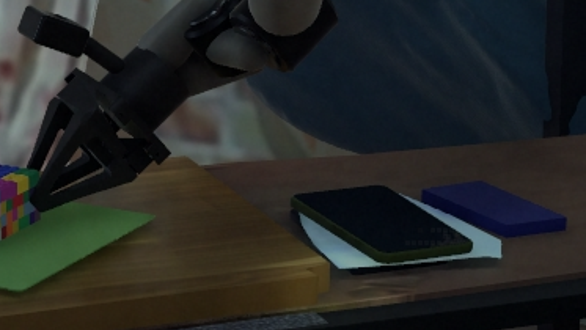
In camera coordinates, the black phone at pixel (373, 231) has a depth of 2.1 metres.
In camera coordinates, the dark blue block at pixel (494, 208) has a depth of 2.1 metres.
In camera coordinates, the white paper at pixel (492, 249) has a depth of 2.1 metres.
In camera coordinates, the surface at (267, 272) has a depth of 1.9 metres.
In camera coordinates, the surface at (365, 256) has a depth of 2.0 metres.
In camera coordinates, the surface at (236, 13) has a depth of 2.0 metres.
